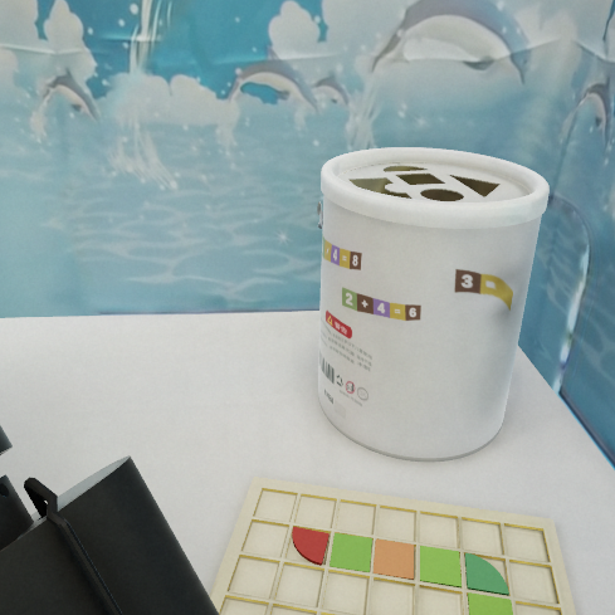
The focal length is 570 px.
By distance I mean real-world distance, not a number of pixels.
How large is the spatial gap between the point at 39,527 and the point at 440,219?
295 millimetres

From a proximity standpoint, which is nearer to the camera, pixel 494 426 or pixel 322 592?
pixel 322 592

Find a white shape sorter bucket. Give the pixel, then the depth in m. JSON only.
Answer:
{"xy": [428, 350], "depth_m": 0.424}

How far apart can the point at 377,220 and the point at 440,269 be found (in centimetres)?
5.6

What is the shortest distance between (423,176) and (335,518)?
0.31 m

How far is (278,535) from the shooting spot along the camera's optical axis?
41.1 centimetres

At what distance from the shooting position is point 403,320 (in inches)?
16.44

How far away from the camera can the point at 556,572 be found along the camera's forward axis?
38.2 cm

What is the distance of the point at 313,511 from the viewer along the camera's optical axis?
429 millimetres

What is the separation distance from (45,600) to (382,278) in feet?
0.99

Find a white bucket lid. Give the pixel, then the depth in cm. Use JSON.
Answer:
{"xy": [531, 190], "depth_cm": 43.9}

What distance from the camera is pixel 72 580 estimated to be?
0.503 ft

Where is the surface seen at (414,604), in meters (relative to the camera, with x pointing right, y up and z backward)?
(0.067, -0.182, -0.367)

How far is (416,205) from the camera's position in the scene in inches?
14.70

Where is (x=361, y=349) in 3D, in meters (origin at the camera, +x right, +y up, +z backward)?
(0.044, -0.031, -0.449)

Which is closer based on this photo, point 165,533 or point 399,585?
point 165,533

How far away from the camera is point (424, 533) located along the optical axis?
41.1cm

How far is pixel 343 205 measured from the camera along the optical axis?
41.0 centimetres

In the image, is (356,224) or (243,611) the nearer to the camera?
(243,611)
